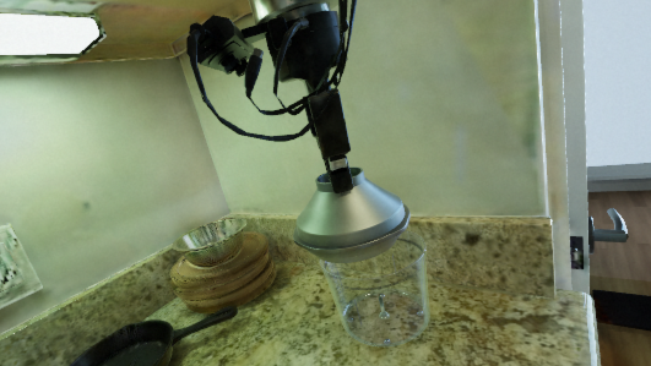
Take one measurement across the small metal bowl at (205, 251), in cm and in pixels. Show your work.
Physical span ≈ 10.8 cm
Edge pixels: (182, 254), (243, 234)
Span in pixels = sqrt((243 - 182)^2 + (254 - 234)^2) = 64 px
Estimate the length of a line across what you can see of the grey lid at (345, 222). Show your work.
Physical span ≈ 10.5 cm
Edge pixels: (319, 258), (376, 183)
Span in pixels = sqrt((376 - 319)^2 + (258 - 183)^2) = 94 px
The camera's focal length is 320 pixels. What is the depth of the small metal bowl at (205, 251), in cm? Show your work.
Distance from the camera = focal length * physical span / span in pixels = 320 * 10.8 / 64 = 54.0 cm
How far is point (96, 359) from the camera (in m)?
0.499
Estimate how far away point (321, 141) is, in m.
0.291
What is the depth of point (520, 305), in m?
0.402
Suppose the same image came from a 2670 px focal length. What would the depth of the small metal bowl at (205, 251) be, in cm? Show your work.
Distance from the camera = focal length * physical span / span in pixels = 2670 * 10.8 / 64 = 450.6 cm
